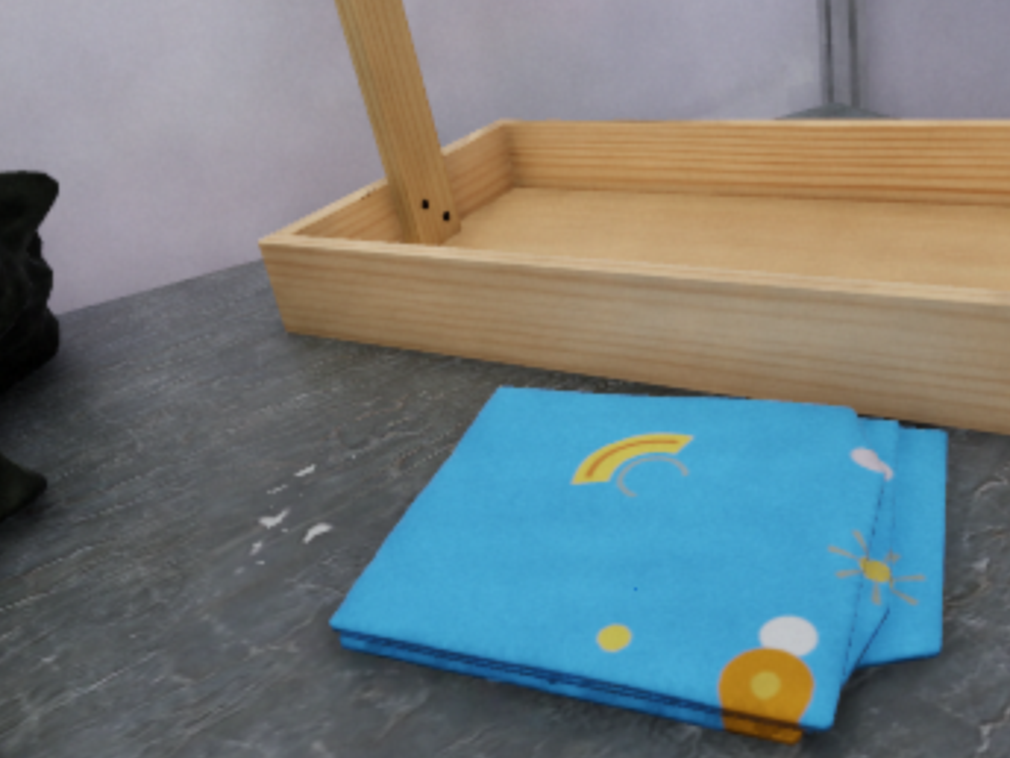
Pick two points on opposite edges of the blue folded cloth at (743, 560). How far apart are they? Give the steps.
Physical span: about 18.6 cm
Opposite edges: (420, 493), (942, 602)
Apparent span = sqrt((942 - 420)^2 + (602 - 493)^2) = 533 px
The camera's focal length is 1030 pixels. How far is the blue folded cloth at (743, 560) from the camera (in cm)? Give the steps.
Distance from the camera = focal length * physical span / apparent span = 1030 * 18.6 / 533 = 35.9 cm
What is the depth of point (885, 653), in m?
0.299
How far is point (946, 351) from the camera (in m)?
0.391
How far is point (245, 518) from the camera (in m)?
0.419
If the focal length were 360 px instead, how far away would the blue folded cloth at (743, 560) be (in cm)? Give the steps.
Distance from the camera = focal length * physical span / apparent span = 360 * 18.6 / 533 = 12.6 cm
